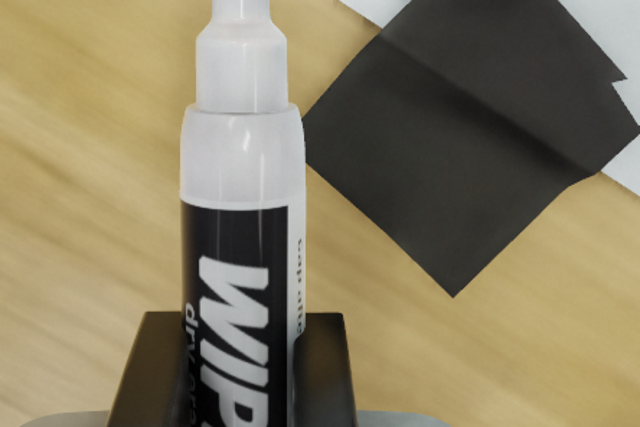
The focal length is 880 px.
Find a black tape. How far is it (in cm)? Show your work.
Location: (414, 120)
Endpoints: (372, 220), (573, 18)
Size in pixels = √((573 - 372)² + (220 - 18)²) = 285 px
True size ≈ 5.2 cm
Distance = focal length × true size / size in pixels = 880 × 5.2 / 285 = 16.1 cm
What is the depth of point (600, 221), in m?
0.178
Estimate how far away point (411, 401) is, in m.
0.194
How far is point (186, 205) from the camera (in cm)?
11.3
